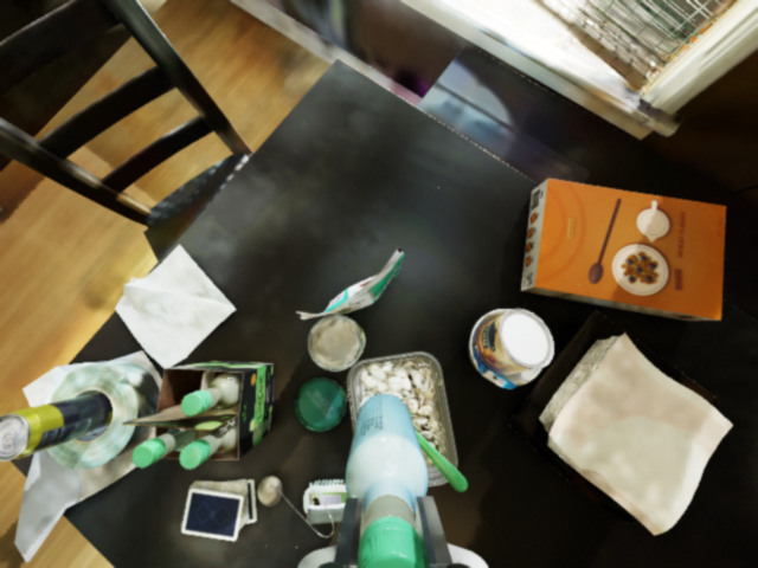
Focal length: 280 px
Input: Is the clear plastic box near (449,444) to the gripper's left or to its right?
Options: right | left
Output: right
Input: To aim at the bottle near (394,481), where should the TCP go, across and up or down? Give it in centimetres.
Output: 0.3 centimeters right, 0.8 centimeters up
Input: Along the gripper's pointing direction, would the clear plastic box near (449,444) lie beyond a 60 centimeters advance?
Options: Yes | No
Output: No
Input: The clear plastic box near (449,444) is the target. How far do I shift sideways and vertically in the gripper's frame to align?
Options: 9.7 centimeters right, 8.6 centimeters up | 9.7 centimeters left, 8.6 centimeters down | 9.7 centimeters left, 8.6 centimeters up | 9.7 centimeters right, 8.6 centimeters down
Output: 9.7 centimeters right, 8.6 centimeters down
